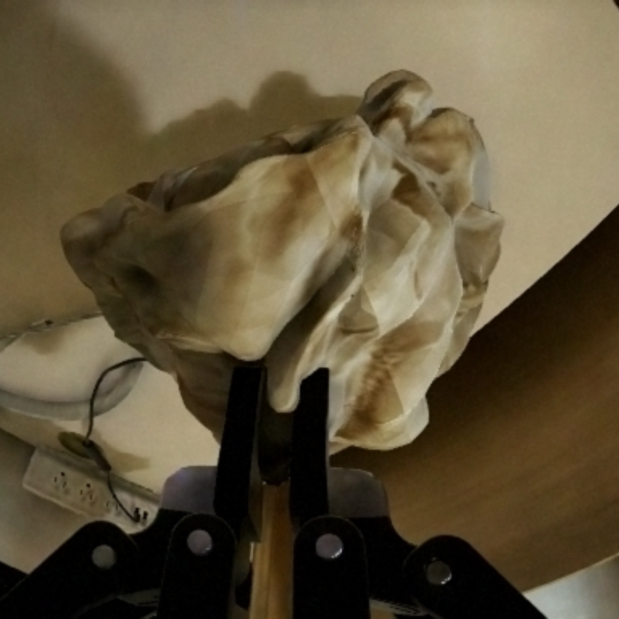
Input: What is the depth gap between the gripper fingertips and the black cable at (97,460), along the approach direction only?
(a) 12 centimeters
(b) 25 centimeters
Output: a
Input: Estimate the left/right move needed to align the gripper with the black cable at (97,460).
(a) left 23 centimeters
(b) right 23 centimeters
Output: a
